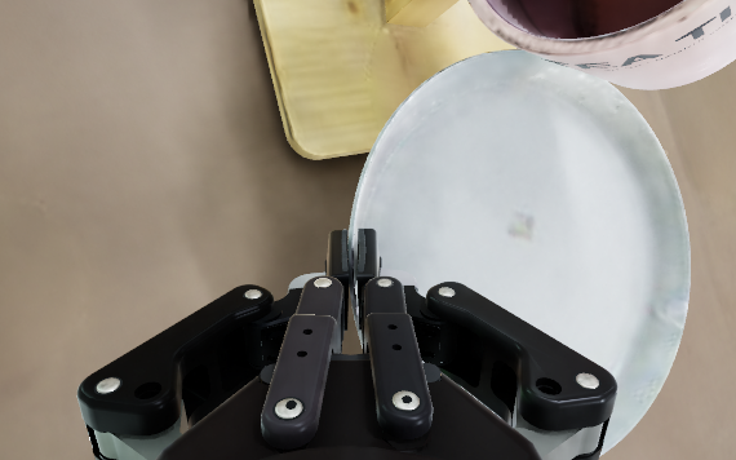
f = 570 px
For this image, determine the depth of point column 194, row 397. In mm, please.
Looks like 160mm.
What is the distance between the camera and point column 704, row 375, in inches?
The camera is 16.2in from point column 704, row 375.
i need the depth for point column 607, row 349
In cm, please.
Looks like 28.0cm.
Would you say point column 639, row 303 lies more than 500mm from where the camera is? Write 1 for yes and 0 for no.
0
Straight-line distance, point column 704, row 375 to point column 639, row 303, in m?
My estimate is 0.175m.
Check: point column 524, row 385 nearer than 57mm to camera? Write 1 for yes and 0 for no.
0
